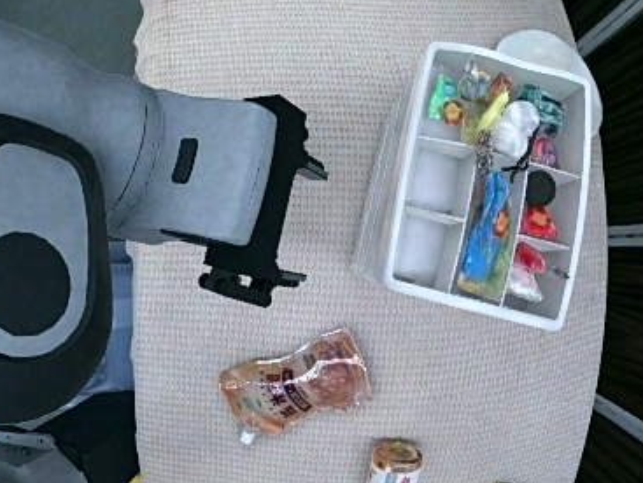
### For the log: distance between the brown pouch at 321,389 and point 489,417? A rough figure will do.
approximately 0.26 meters

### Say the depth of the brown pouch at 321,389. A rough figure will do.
approximately 0.49 meters

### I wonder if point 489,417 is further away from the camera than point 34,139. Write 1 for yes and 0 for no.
1

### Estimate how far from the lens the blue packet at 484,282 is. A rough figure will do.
approximately 0.30 meters

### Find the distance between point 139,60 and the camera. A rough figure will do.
approximately 0.52 meters

